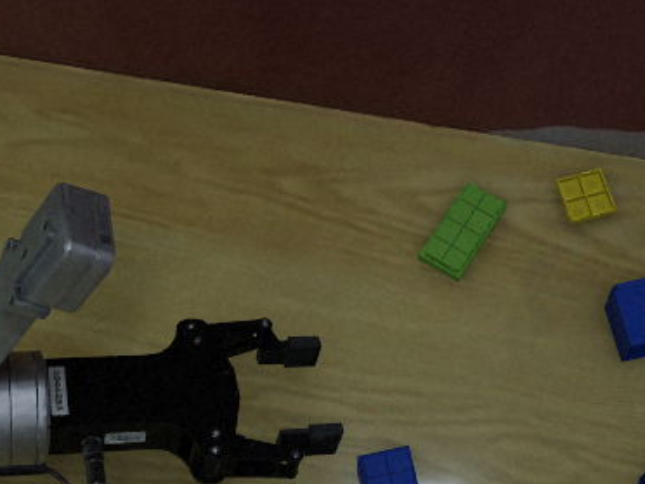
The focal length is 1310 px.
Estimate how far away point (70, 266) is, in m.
0.551
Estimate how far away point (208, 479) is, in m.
0.671
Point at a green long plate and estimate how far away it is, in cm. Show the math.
Pixel: (477, 224)
Endpoints: (437, 270), (487, 192)
Size in the image = √((487 − 437)² + (270 − 192)²) = 93 px
Physical size ≈ 6.3 cm
Distance from the camera = focal length × physical size / size in the image = 1310 × 6.3 / 93 = 88.7 cm
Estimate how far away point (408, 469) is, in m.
0.774
